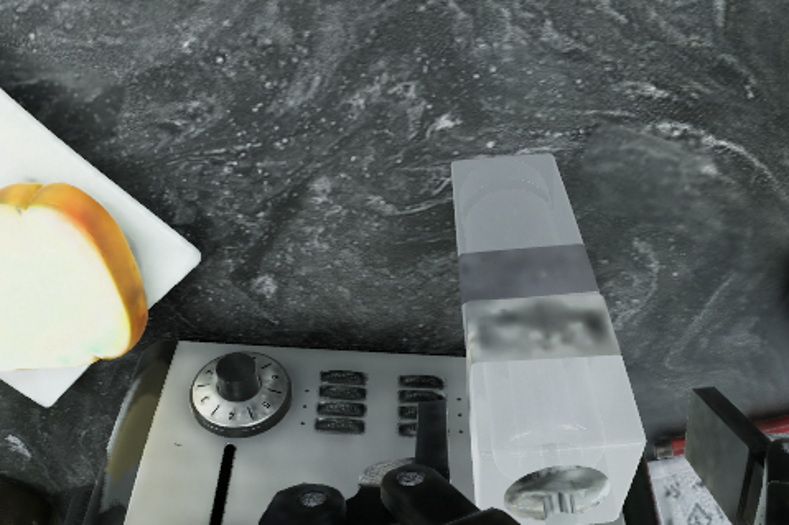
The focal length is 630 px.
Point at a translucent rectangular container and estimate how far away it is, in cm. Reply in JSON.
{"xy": [560, 384], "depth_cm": 17.3}
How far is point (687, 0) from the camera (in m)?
0.216
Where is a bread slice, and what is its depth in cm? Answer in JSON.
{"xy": [5, 274], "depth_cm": 25.0}
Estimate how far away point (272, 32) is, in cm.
21.8
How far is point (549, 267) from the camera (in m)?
0.208
